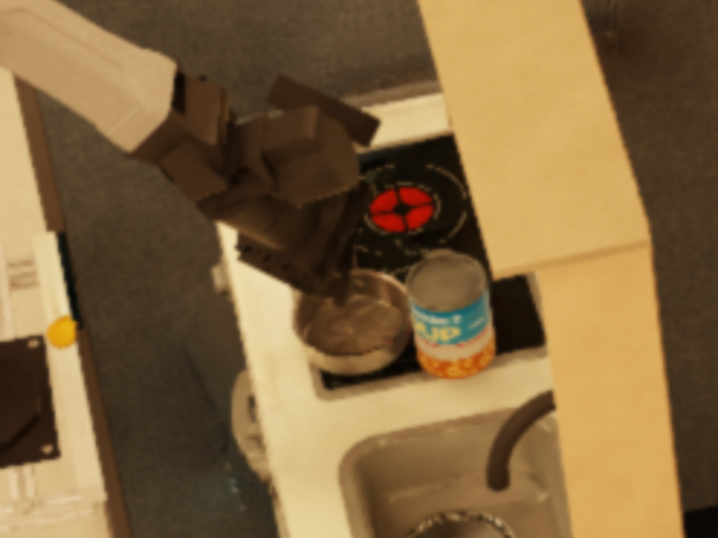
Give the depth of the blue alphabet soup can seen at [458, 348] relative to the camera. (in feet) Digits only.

14.2

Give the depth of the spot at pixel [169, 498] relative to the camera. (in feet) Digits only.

16.5

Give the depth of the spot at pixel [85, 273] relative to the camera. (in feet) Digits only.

15.9

